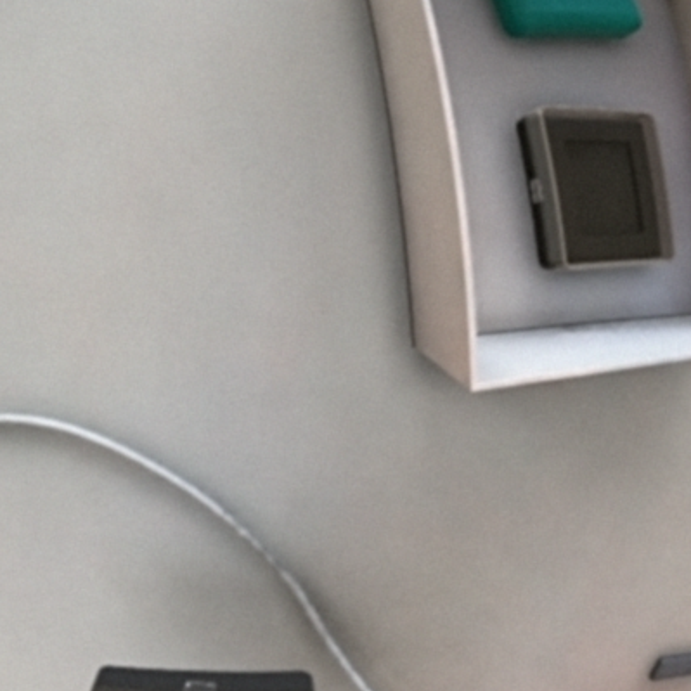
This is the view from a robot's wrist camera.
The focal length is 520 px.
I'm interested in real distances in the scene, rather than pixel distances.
**Question:** need distance pixel <345, 231> to pixel <137, 336>
**Answer:** ~6.7 cm

**Question:** Please verify whether the lens is less than 8.4 cm from pixel <137, 336>.
**Answer:** nope

**Question:** depth of pixel <374, 260>
**Answer:** ~14.6 cm

**Question:** What is the true 3D distance from pixel <71, 38> to pixel <47, 530>?
**Answer:** ~16.3 cm

**Question:** Does pixel <345, 231> fall at a range of less than 21 cm from the camera?
**Answer:** yep

**Question:** How far off is pixel <70, 444> from whoever took this picture?
**Answer:** ~14.5 cm

**Question:** What is the distance between pixel <70, 444> and pixel <374, 260>, measured point to point?
**Answer:** ~10.8 cm

**Question:** is pixel <194, 477> further away than 7 cm from cam
**Answer:** yep

